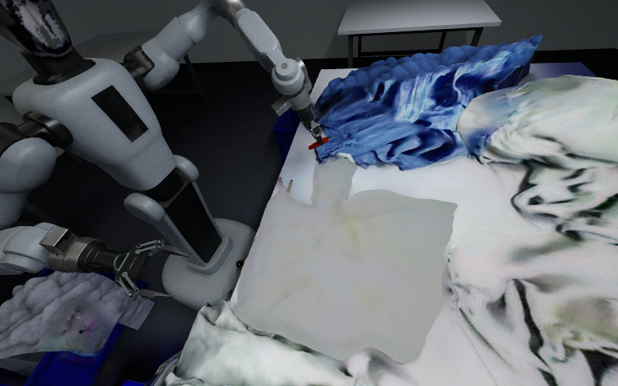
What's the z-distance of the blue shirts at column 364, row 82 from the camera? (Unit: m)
1.31
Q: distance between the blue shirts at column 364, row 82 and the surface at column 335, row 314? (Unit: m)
1.14
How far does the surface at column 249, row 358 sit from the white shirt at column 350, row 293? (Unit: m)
0.28
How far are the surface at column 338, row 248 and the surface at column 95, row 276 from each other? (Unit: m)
1.34
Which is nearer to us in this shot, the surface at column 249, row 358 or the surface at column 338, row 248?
surface at column 249, row 358
